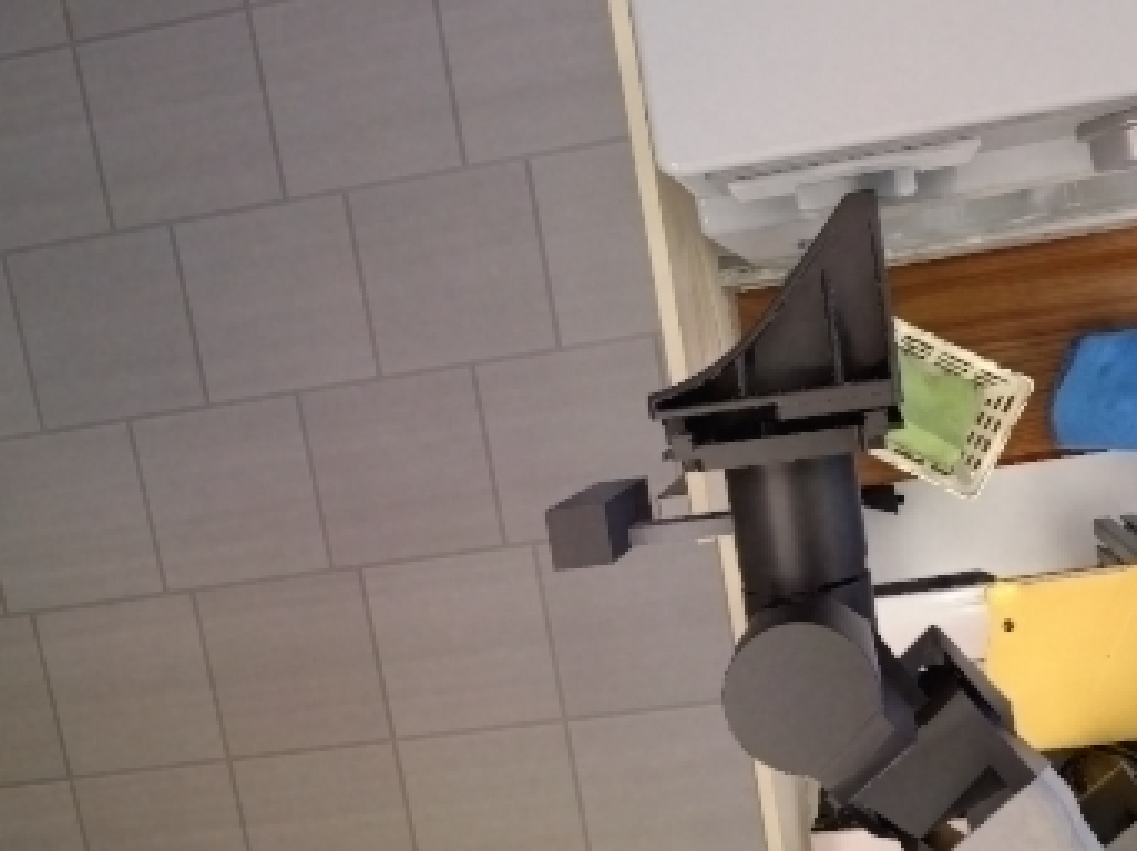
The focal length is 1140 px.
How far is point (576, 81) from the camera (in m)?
1.76
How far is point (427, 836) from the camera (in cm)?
196.7
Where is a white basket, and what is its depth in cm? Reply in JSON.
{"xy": [972, 490], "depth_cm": 86.0}
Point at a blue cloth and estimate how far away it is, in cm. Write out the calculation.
Location: (1092, 390)
Endpoints: (1106, 332), (1120, 451)
Size in pixels = sqrt((1120 - 1106)**2 + (451 - 332)**2) = 120 px
True size ~ 9.3 cm
Depth = focal length * true size / size in pixels = 1140 * 9.3 / 120 = 88.3 cm
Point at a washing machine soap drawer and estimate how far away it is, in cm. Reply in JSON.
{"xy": [895, 181], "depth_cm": 47.1}
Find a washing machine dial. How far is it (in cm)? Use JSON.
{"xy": [1115, 137], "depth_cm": 44.9}
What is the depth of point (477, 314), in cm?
183.3
